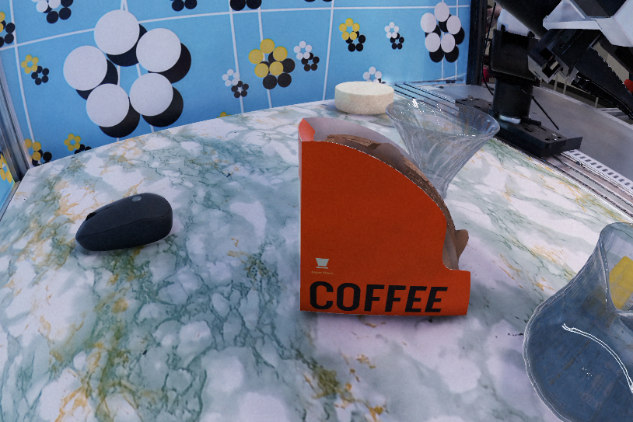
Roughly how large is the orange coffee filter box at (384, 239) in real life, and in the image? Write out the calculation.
Actual span ~ 12.0 cm
Endpoints: (384, 135), (384, 315)
Span in pixels = 315 - 135 = 180 px
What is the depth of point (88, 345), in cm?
23.0
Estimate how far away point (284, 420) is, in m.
0.189
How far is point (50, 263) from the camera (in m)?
0.306
